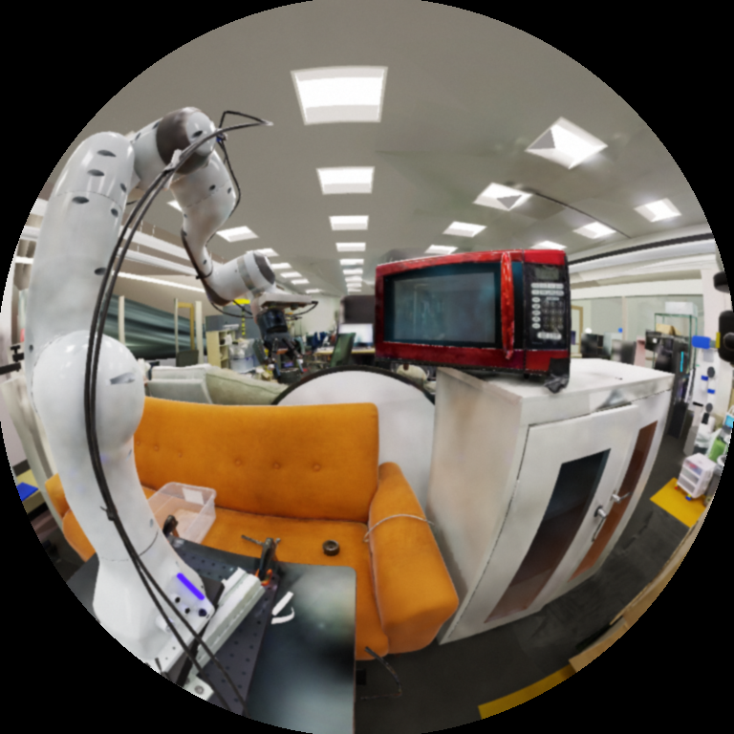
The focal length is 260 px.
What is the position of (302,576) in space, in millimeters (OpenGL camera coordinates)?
(-120, -391, -353)

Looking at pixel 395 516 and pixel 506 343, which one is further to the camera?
pixel 395 516

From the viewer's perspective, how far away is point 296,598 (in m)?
0.30

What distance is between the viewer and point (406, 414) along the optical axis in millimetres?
1171

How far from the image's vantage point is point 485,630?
0.56 meters

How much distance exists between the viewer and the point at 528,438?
1.297 ft

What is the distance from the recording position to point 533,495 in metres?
0.42

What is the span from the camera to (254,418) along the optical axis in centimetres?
103.0

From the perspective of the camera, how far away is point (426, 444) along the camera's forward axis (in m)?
1.18

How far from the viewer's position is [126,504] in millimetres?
155

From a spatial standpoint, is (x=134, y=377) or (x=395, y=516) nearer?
(x=134, y=377)

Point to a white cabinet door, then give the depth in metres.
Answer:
[520, 561], 0.458 metres

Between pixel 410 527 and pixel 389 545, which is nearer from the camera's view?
pixel 389 545

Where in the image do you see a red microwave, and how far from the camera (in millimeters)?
(452, 330), 542 millimeters

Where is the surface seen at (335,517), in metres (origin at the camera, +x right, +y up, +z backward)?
(-0.124, -0.601, -0.894)

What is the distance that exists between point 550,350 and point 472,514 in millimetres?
433

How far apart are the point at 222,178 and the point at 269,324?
362 mm

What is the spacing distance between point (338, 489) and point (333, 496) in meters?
0.04

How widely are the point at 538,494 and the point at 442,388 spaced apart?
443 mm
